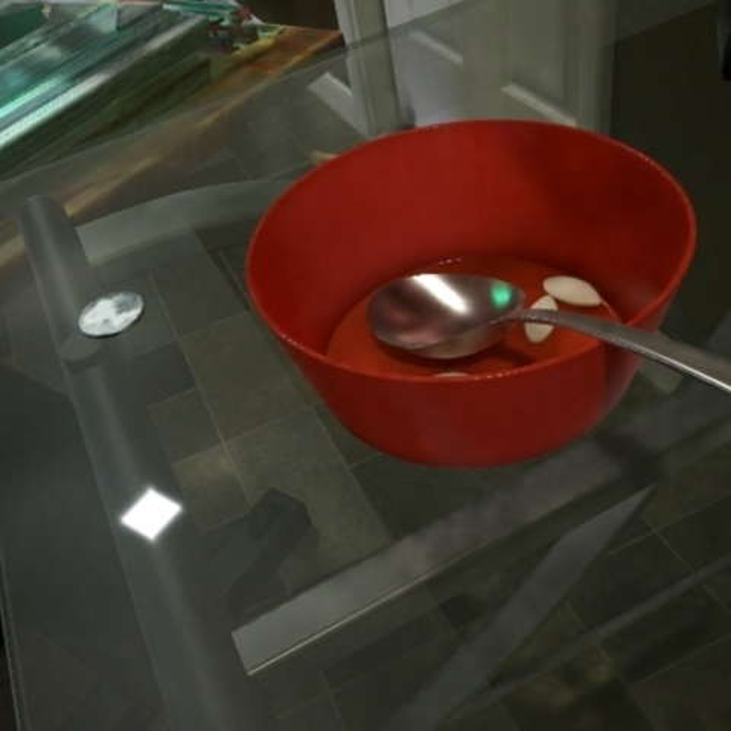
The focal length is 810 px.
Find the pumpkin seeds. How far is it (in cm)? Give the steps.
Location: (579, 294)
Edge pixels: (543, 284), (599, 298)
Apparent span = sqrt((599 - 543)**2 + (298 - 284)**2) = 58 px
Actual span ~ 1.9 cm
Distance = focal length * actual span / apparent span = 810 * 1.9 / 58 = 26.5 cm
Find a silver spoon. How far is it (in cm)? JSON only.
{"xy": [413, 317], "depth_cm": 26.4}
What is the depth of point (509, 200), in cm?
26.9
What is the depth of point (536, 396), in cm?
18.5
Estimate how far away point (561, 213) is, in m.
0.261
